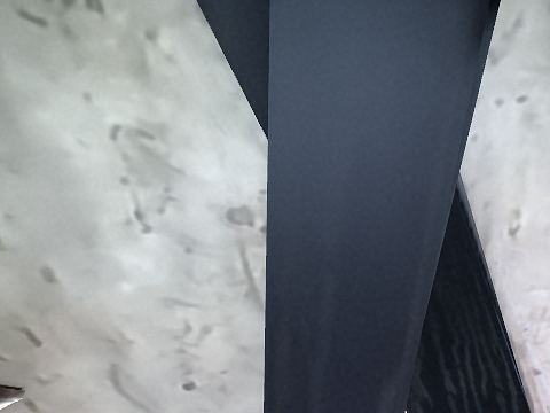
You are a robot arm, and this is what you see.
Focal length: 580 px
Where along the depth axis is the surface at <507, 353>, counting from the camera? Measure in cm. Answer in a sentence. That's 22.0 centimeters.
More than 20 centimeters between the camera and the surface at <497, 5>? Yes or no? no
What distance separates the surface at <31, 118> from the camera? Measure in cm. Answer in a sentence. I'd estimate 21.5 centimeters.
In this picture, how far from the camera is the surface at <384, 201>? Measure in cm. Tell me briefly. Maybe 15.2 centimeters.
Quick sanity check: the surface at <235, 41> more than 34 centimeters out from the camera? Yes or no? no
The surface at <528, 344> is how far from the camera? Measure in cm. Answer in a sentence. Its depth is about 25.8 centimeters.
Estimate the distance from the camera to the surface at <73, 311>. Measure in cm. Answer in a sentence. That's 26.1 centimeters.
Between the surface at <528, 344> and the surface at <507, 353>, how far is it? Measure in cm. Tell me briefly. Roughly 4.7 centimeters.
